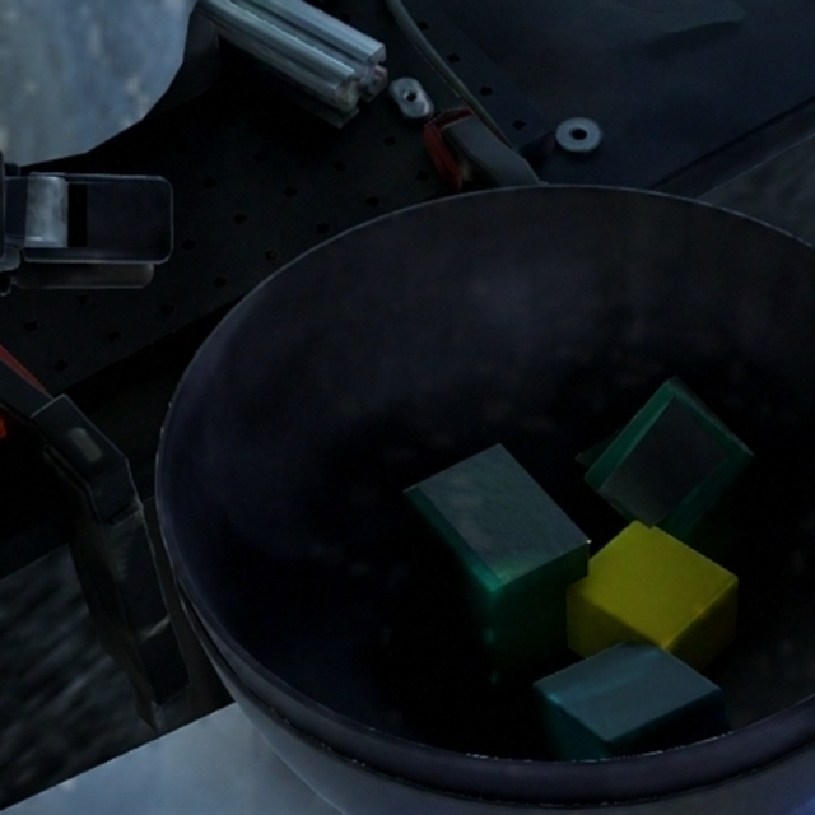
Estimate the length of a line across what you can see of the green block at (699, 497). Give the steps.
True span ~ 3.8 cm
Endpoints: (626, 423), (742, 540)
Apparent span = sqrt((742 - 626)**2 + (540 - 423)**2) = 165 px
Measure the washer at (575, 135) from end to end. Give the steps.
True span ~ 2.1 cm
Endpoints: (555, 135), (603, 135)
Apparent span = 603 - 555 = 48 px
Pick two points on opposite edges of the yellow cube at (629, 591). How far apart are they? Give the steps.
True span ~ 3.7 cm
Endpoints: (570, 584), (737, 605)
Apparent span = sqrt((737 - 570)**2 + (605 - 584)**2) = 168 px
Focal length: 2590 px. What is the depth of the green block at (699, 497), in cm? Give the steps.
Depth = focal length * true span / apparent span = 2590 * 3.8 / 165 = 59.6 cm
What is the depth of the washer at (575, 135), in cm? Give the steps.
Depth = focal length * true span / apparent span = 2590 * 2.1 / 48 = 113.3 cm
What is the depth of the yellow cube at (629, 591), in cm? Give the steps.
Depth = focal length * true span / apparent span = 2590 * 3.7 / 168 = 57.0 cm
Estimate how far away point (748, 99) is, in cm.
114.8
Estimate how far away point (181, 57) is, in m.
1.127
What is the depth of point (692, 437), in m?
0.588
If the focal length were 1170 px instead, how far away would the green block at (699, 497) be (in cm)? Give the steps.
Depth = focal length * true span / apparent span = 1170 * 3.8 / 165 = 26.9 cm
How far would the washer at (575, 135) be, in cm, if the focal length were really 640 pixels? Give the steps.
Depth = focal length * true span / apparent span = 640 * 2.1 / 48 = 28.0 cm
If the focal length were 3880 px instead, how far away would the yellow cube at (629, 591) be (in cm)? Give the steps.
Depth = focal length * true span / apparent span = 3880 * 3.7 / 168 = 85.5 cm
